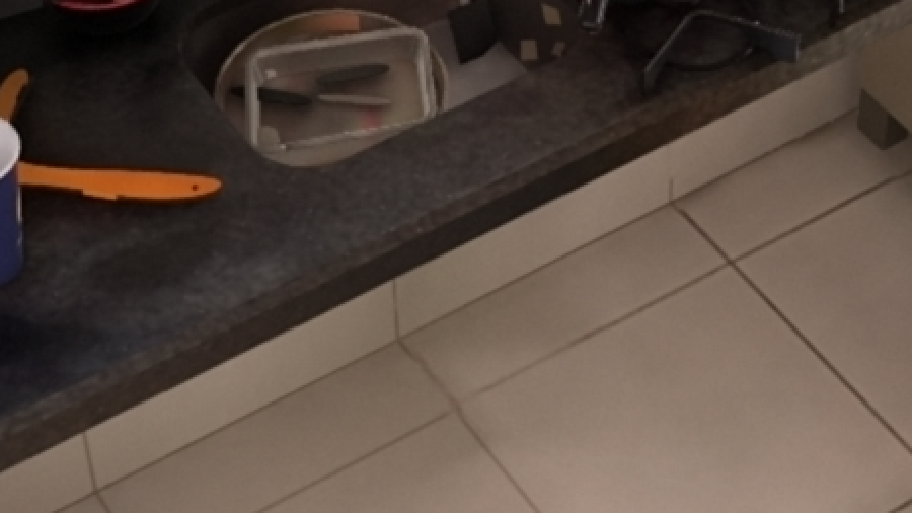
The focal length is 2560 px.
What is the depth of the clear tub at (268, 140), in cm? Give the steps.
True size ~ 20.2 cm
Opposite edges: (245, 110), (433, 82)
Apparent size = sqrt((433 - 245)**2 + (110 - 82)**2) = 190 px
Distance from the camera = focal length * true size / apparent size = 2560 * 20.2 / 190 = 272.2 cm
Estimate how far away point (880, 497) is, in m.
3.408
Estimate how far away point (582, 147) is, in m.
2.614
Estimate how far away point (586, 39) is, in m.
2.741
